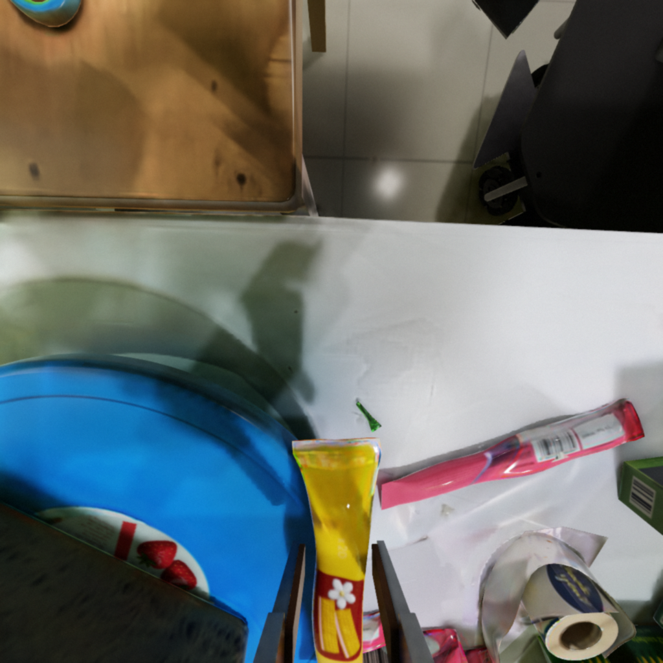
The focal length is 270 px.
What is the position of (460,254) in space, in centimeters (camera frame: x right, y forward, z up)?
(9.0, 18.8, 5.4)

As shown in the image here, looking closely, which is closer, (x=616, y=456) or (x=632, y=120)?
(x=616, y=456)

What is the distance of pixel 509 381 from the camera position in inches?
8.31

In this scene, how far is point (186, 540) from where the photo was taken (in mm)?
171

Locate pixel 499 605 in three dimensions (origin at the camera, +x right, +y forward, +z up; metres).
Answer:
(0.152, 0.244, -0.248)

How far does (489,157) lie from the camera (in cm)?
71.5

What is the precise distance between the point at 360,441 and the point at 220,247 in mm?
155

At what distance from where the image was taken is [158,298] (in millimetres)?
195

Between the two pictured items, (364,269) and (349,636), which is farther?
(364,269)

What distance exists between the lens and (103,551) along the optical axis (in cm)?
17.2

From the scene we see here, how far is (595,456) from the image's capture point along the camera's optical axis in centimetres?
22.8

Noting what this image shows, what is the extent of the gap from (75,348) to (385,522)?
294 mm

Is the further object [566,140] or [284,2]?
[566,140]

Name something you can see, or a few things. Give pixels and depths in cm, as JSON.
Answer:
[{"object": "pink snack bar", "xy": [567, 438], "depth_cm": 20.7}, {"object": "yellow snack bar", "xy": [346, 511], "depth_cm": 12.0}]

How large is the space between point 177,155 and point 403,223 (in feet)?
0.469

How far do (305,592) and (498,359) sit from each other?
214 mm

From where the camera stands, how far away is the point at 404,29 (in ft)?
2.474

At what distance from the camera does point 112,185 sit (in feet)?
0.519
